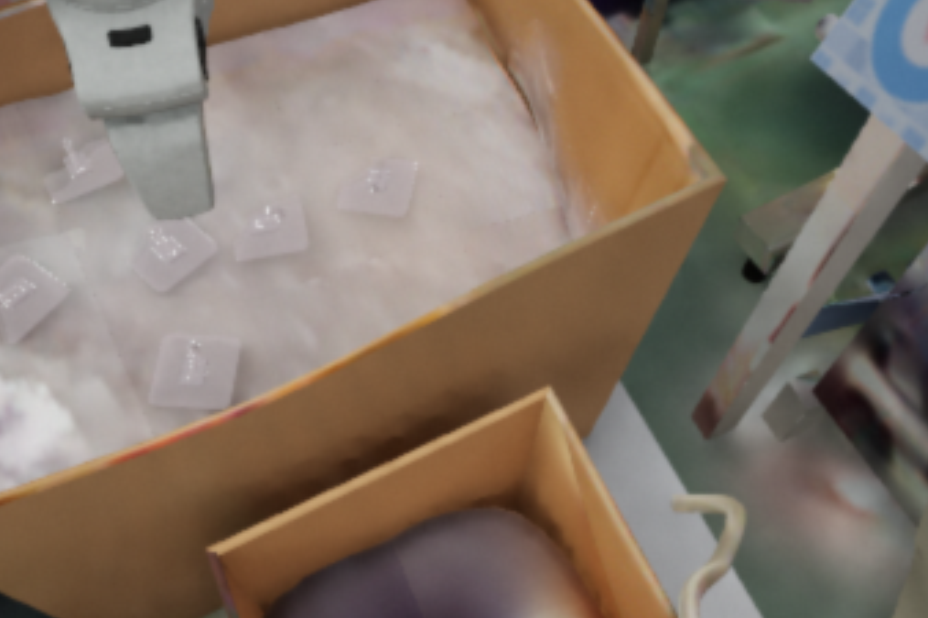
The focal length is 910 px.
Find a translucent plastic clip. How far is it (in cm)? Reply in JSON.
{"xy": [278, 218], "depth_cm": 71.7}
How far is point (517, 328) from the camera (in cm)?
63.7
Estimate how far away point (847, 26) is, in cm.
53.0
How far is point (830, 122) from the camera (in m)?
1.822
